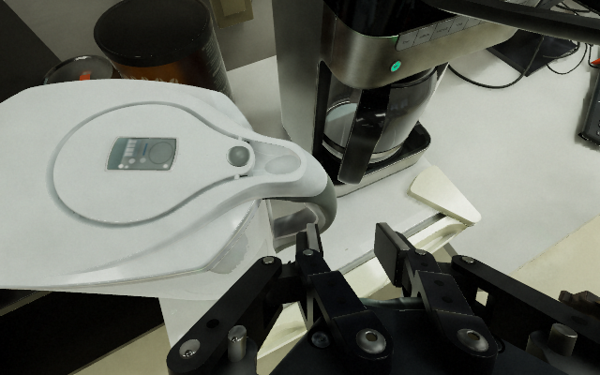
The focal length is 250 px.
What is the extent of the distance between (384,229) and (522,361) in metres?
0.087

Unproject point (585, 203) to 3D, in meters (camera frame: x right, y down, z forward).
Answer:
(0.631, 0.036, 0.558)

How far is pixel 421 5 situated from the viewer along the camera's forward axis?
16.3cm

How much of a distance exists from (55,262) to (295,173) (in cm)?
12.5

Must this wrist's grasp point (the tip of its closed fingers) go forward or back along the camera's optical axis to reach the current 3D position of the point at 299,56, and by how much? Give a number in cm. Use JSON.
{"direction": "forward", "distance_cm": 11.5}

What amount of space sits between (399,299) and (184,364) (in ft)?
0.230

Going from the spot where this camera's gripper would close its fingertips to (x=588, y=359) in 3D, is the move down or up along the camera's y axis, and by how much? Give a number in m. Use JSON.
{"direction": "down", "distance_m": 0.018}

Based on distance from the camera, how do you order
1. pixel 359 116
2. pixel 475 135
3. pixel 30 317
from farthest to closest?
pixel 30 317 > pixel 475 135 > pixel 359 116

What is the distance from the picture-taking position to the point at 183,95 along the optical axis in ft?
0.554

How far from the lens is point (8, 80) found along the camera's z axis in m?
0.285

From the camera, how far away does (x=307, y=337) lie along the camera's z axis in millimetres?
74

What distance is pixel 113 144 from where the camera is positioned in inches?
5.63

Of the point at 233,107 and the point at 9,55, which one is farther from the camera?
the point at 9,55

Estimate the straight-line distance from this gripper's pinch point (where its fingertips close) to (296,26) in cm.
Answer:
22.0

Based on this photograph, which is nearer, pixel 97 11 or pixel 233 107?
pixel 233 107

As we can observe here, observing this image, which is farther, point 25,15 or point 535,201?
point 535,201

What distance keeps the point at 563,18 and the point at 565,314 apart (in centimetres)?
9.0

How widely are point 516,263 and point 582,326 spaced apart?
1.810 feet

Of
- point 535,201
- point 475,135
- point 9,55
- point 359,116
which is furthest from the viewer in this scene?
point 475,135

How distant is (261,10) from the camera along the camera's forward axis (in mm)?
539

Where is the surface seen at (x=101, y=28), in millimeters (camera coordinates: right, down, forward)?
(-278, -223, 354)

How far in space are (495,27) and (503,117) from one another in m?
0.587

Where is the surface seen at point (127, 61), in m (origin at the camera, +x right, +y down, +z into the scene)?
(-0.225, -0.164, 0.329)

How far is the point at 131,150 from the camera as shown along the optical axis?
0.466 ft

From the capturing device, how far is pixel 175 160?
142 millimetres

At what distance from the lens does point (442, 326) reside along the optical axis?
0.223 ft

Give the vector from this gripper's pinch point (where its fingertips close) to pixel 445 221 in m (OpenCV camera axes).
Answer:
(0.201, 0.021, 0.234)
